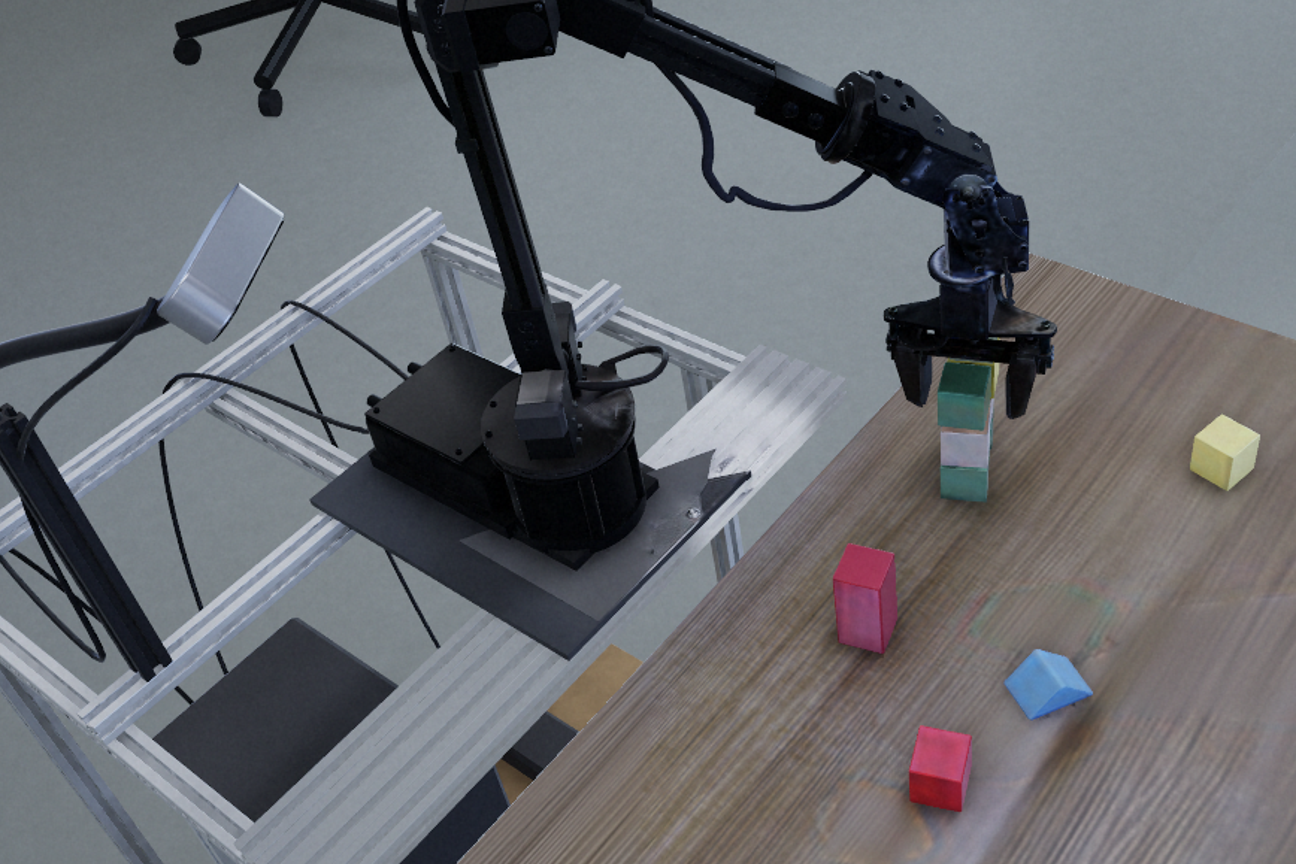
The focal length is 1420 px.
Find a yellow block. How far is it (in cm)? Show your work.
Pixel: (1234, 454)
Endpoints: (1208, 480), (1240, 423)
Span in the image = sqrt((1240 - 1208)^2 + (480 - 423)^2) = 65 px
True span ≈ 4.1 cm
Distance = focal length * true span / span in the image = 1420 * 4.1 / 65 = 89.6 cm
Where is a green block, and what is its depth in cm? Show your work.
Pixel: (956, 406)
Endpoints: (960, 428), (967, 364)
Span in the image = sqrt((967 - 960)^2 + (428 - 364)^2) = 64 px
True span ≈ 4.0 cm
Distance = focal length * true span / span in the image = 1420 * 4.0 / 64 = 88.8 cm
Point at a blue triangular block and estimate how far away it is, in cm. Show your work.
Pixel: (1041, 670)
Endpoints: (1027, 657), (1061, 707)
Span in the image = sqrt((1061 - 1027)^2 + (707 - 657)^2) = 60 px
True span ≈ 3.3 cm
Distance = focal length * true span / span in the image = 1420 * 3.3 / 60 = 78.1 cm
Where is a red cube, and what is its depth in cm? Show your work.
Pixel: (942, 763)
Endpoints: (932, 805), (947, 731)
Span in the image = sqrt((947 - 932)^2 + (805 - 731)^2) = 76 px
True span ≈ 4.0 cm
Distance = focal length * true span / span in the image = 1420 * 4.0 / 76 = 74.7 cm
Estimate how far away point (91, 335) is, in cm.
66.4
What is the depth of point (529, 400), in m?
0.837
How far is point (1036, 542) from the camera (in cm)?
90.0
